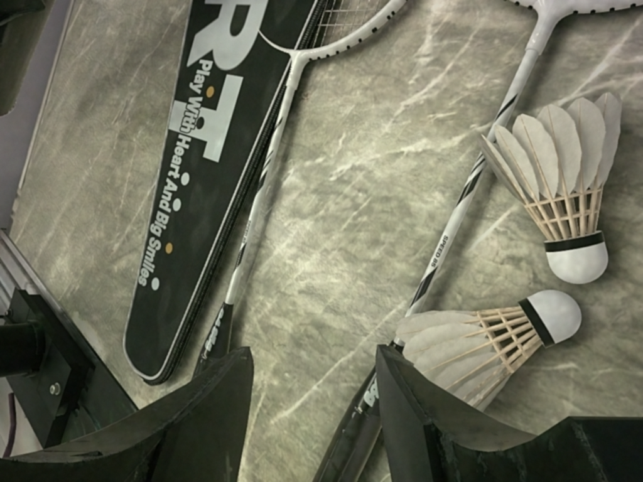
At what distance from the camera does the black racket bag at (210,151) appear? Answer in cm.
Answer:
39.5 centimetres
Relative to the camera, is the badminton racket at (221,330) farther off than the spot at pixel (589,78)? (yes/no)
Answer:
Yes
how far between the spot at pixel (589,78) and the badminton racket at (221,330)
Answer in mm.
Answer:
311 millimetres
